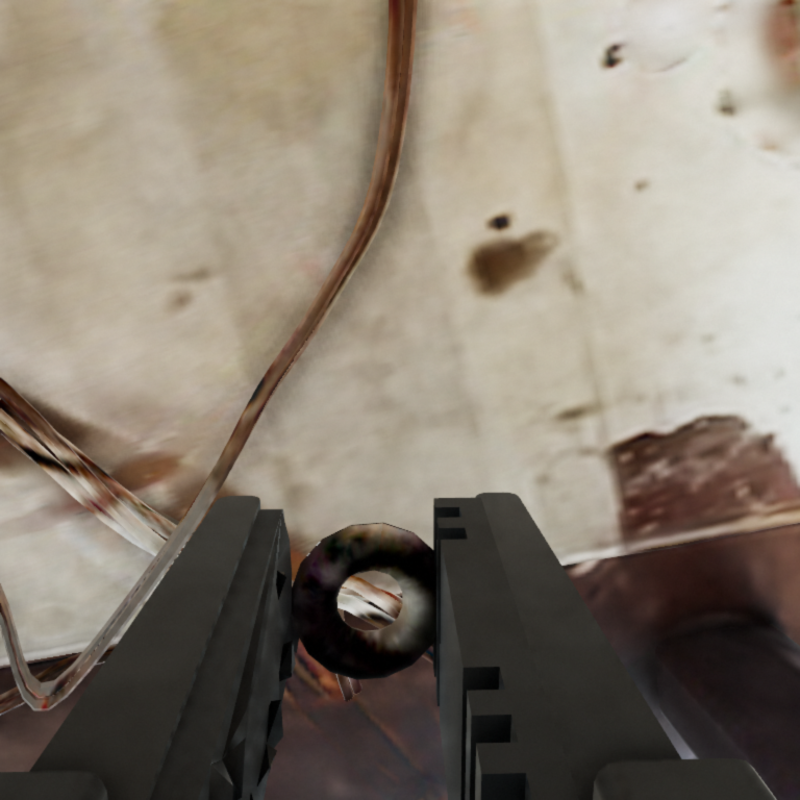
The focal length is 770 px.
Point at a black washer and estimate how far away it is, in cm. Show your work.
Position in the image: (376, 551)
Edge pixels: (364, 524), (364, 678)
Apparent size = 678 - 524 = 154 px
Actual size ≈ 1.4 cm
Distance from the camera = focal length × actual size / apparent size = 770 × 1.4 / 154 = 7.0 cm
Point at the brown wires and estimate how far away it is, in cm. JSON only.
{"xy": [81, 478], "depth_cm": 15.1}
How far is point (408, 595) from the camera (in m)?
0.066
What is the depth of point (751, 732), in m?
0.145
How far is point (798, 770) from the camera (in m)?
0.133
